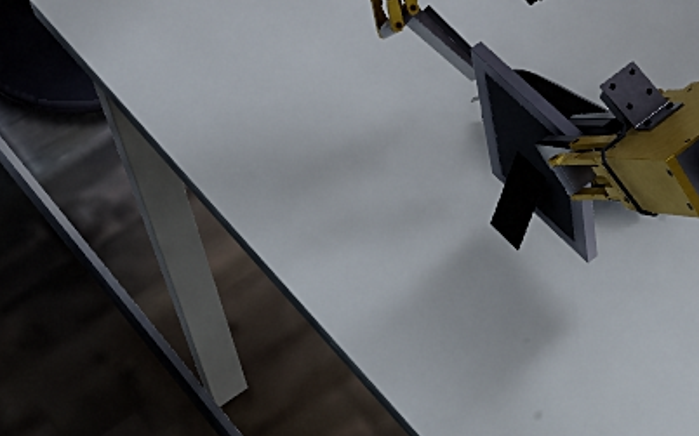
| nearest pick (the surface at (126, 218), the surface at (390, 275)) | The surface at (390, 275) |
| est. distance the surface at (468, 146) to the surface at (390, 275) | 0.14m |
| distance the surface at (21, 303) to the surface at (126, 218) | 0.19m |
